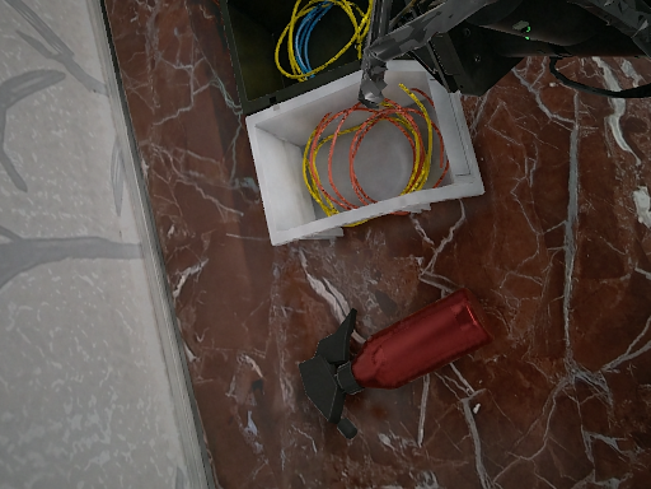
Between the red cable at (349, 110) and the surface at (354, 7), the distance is 128 millimetres.
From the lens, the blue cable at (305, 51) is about 620 millimetres away.
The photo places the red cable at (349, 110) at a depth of 545 millimetres.
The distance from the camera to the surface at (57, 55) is 708 millimetres.
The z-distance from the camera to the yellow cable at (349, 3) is 597 millimetres.
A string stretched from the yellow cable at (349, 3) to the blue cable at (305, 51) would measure 62 millimetres.
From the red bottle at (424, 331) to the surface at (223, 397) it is 245 millimetres.
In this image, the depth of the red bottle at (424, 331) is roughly 511 millimetres.
